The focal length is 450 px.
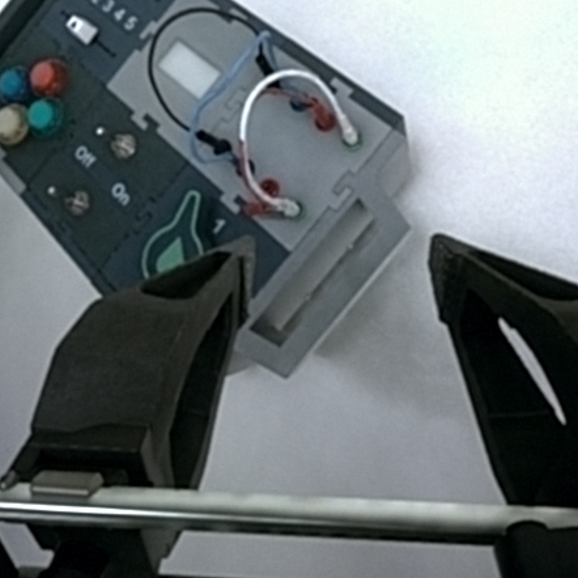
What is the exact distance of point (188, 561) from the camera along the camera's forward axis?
1.285 ft

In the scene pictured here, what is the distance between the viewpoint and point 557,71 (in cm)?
30.6

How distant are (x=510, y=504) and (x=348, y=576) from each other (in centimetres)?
28.7

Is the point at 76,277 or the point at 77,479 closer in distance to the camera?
the point at 77,479

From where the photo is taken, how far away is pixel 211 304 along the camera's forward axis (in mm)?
104

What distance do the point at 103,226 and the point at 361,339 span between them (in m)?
0.207

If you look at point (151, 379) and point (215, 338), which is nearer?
point (151, 379)

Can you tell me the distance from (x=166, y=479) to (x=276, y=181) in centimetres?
21.5

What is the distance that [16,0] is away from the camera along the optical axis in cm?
35.7

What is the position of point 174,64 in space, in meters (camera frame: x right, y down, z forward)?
(-0.084, -0.166, 0.308)

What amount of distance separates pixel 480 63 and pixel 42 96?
349 millimetres

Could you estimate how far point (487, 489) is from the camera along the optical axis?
0.326 m

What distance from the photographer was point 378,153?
0.261m

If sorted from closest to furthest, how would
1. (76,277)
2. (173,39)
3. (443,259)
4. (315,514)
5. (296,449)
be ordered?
(315,514) < (443,259) < (173,39) < (296,449) < (76,277)

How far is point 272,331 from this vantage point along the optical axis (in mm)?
309

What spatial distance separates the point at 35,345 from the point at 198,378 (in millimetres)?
384

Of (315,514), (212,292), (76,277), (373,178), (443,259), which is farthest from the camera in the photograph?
(76,277)

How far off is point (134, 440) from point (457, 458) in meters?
0.304

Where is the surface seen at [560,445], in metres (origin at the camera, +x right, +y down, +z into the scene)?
(0.063, 0.035, 0.110)

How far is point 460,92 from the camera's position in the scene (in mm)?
328

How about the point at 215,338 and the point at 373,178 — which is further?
the point at 373,178

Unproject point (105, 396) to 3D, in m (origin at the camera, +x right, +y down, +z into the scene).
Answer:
(-0.031, 0.017, 0.081)

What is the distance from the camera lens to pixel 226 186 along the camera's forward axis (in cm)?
29.1
